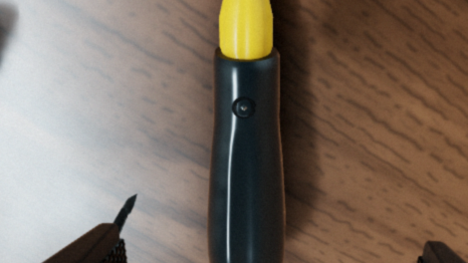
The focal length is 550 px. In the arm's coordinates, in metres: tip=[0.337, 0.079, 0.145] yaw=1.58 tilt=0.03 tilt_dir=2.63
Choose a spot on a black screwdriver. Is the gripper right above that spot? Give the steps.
Black screwdriver: pixel (259, 192)
Where the gripper would land: (274, 130)
Error right in the picture ≈ -0.003 m
Error up in the picture ≈ -0.015 m
Picture right, in the arm's axes = (cos(yaw), sin(yaw)) = (cos(1.58), sin(1.58)) = (-0.009, 1.000)
Picture up, in the arm's axes = (-sin(yaw), cos(yaw)) = (-1.000, -0.009)
Move = error right × picture right + error up × picture up = -0.003 × (-0.009, 1.000) + (-0.015) × (-1.000, -0.009) = (0.015, -0.003) m
Goal = tip + move = (0.337, 0.079) + (0.015, -0.003) = (0.352, 0.076) m
Length of the move = √(0.015² + (-0.003)²) = 0.015 m
Lined up (within 0.02 m)? 0.015 < 0.02, so yes
